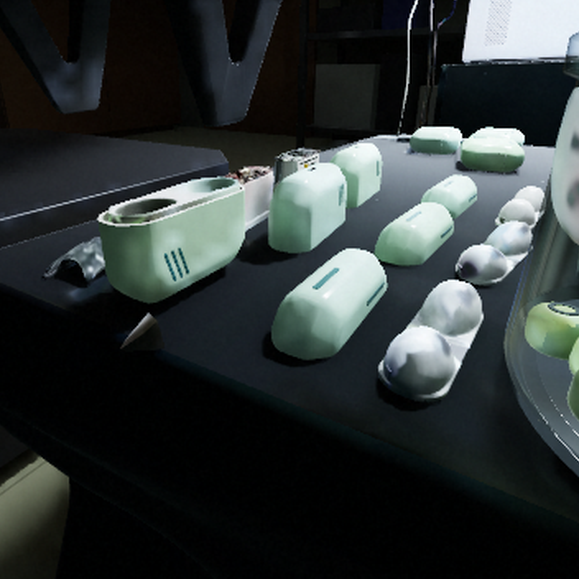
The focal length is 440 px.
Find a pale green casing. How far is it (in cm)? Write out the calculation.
Position in the image: (346, 306)
Edge pixels: (301, 282), (356, 327)
Span in pixels = sqrt((356 - 301)**2 + (327 - 282)**2) = 71 px
Actual span ~ 2.1 cm
Depth = focal length * actual span / span in pixels = 440 * 2.1 / 71 = 13.0 cm
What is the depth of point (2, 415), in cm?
18.4
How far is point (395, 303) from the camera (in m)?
0.146
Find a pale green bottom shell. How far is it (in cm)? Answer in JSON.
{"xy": [150, 260], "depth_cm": 12.9}
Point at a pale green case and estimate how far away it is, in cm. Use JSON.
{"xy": [497, 158], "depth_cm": 33.2}
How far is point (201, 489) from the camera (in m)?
0.113
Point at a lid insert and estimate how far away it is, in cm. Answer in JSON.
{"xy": [430, 372], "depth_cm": 10.2}
